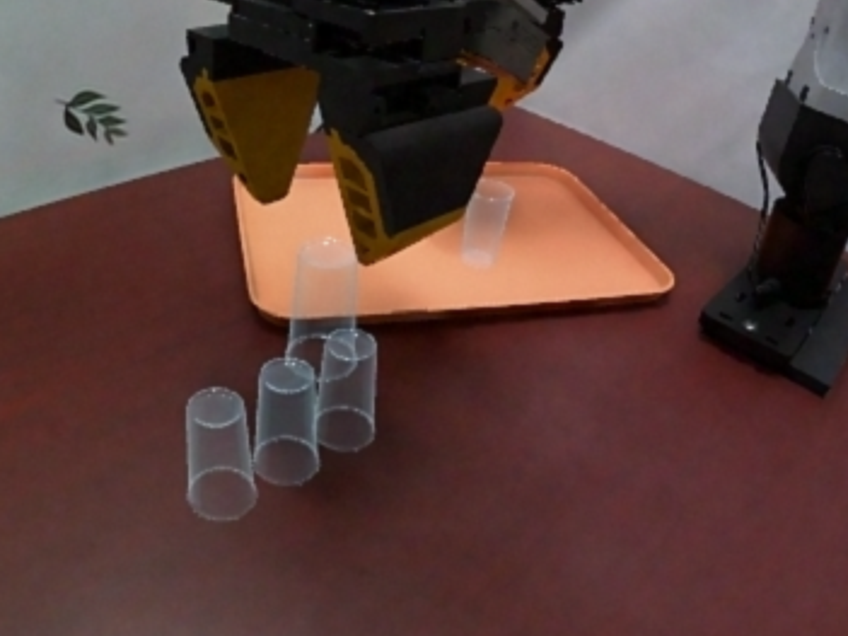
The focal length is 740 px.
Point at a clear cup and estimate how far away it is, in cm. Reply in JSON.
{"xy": [334, 332], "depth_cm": 30.0}
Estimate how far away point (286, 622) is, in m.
0.258
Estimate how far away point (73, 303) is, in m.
0.417
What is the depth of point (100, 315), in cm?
41.1
